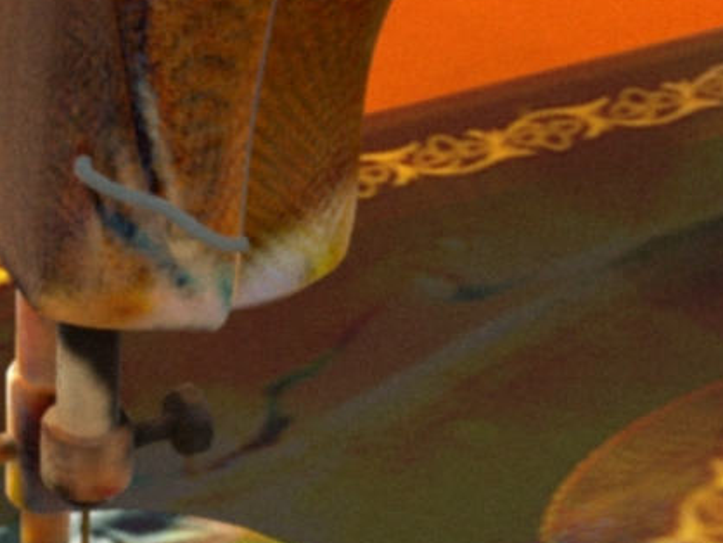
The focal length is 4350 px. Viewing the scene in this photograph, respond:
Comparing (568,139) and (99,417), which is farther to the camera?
(568,139)

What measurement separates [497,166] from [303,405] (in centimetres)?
5.6

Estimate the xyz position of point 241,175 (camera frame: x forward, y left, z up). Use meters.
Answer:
(0.400, 0.011, 0.009)

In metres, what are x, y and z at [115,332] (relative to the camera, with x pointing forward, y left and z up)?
(0.424, 0.024, -0.006)

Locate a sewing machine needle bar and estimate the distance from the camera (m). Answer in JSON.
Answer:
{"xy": [92, 426], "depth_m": 0.429}

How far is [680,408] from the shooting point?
500 millimetres

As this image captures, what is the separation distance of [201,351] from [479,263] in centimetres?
3.8

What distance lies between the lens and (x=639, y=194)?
536 mm

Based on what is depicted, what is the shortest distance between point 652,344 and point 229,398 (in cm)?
5.1

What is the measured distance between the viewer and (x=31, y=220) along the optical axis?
40.9cm

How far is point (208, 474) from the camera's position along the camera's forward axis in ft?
1.594

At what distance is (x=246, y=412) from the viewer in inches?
19.52

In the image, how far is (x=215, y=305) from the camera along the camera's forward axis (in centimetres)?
40.9

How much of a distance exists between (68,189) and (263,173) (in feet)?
0.060

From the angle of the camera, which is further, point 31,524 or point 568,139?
point 568,139

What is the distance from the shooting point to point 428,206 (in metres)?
0.532

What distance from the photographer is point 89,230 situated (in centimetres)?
40.5
